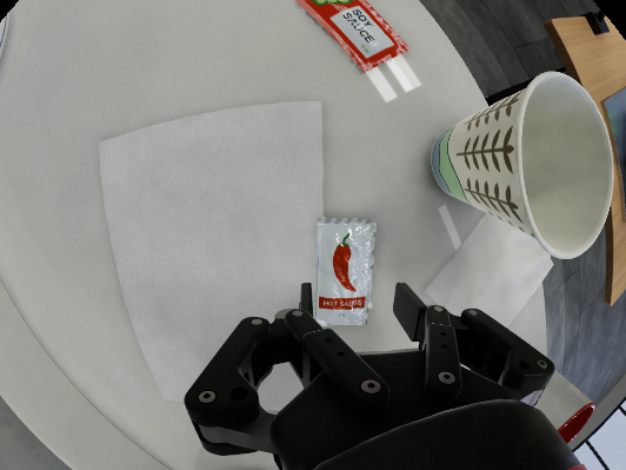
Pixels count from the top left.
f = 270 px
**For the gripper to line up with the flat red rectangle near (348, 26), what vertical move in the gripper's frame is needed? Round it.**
19 cm up.

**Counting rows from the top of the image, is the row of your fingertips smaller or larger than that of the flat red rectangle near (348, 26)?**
Larger.

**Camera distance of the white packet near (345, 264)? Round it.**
Roughly 20 cm.

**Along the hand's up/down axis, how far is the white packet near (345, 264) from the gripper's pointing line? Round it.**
1 cm up.

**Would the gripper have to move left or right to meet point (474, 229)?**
Right.

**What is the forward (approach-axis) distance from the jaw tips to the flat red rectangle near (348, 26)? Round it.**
Roughly 3 cm.

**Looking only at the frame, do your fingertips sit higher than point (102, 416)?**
Yes.

